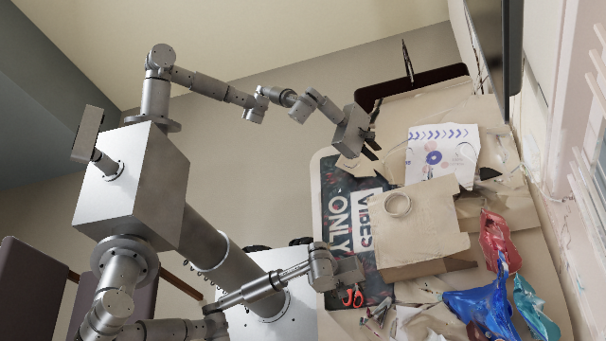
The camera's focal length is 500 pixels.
When the white printed card sheet at <448, 136> and the blue metallic wrapping paper at <493, 303> are compared by camera distance, the farther is the white printed card sheet.
From the brown cardboard box at <395, 251> to the teal metallic wrapper at <540, 320> it is 1.4 ft.
From the lens, the teal metallic wrapper at <540, 320> is about 3.8 ft away.
From where the picture was taken, the point at <455, 195> is about 5.4 ft away.
The camera sees the brown cardboard box at <395, 251> at a depth of 4.8 ft.
Weighing the point at <451, 109> against the point at <377, 331> for camera distance, the nearer is the point at <377, 331>.
